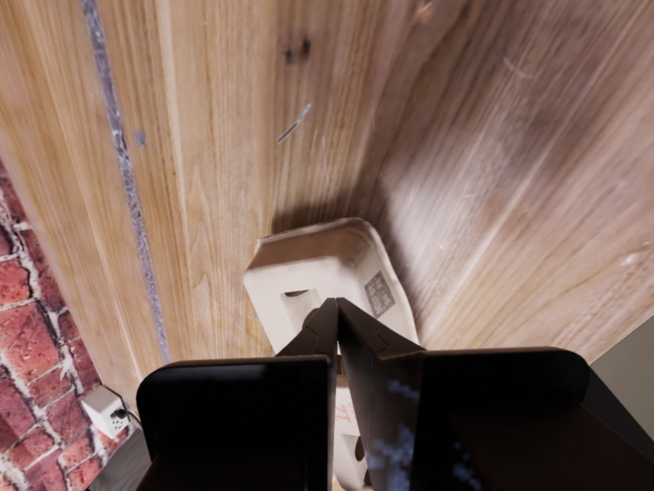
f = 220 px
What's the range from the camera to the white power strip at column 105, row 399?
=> about 55.7 centimeters
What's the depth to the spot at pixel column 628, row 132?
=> about 11.5 centimeters
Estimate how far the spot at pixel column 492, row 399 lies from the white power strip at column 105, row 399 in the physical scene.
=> about 87.6 centimeters
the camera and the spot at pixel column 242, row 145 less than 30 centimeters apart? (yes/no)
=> yes
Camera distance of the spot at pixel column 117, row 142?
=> about 23.4 centimeters
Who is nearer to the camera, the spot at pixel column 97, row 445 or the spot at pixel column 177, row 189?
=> the spot at pixel column 177, row 189
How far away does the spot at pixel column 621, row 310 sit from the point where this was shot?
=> about 14.7 centimeters
